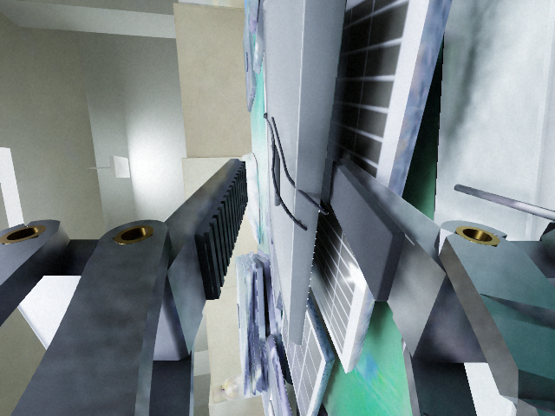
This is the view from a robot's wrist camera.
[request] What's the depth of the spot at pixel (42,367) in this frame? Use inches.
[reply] Depth: 0.8 inches.
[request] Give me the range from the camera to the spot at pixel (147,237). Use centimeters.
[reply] It's roughly 3.9 centimeters from the lens.
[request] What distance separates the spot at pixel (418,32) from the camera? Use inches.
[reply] Its depth is about 2.7 inches.
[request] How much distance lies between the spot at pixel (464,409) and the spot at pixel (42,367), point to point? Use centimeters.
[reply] Just about 6.0 centimeters.
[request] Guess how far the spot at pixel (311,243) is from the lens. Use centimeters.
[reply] Approximately 12.4 centimeters.
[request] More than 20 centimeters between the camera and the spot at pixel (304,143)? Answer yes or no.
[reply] No
